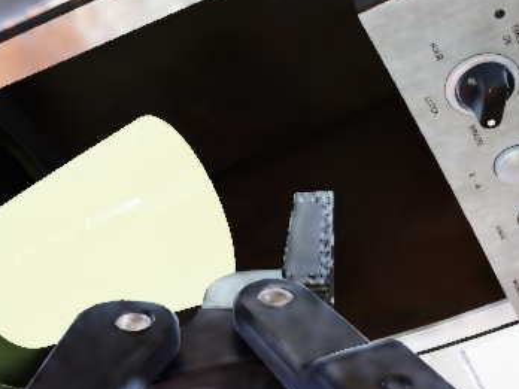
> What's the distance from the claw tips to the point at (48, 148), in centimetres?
31.3 cm
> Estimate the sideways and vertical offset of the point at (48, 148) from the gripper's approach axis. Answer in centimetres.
17.4 cm left, 7.4 cm down
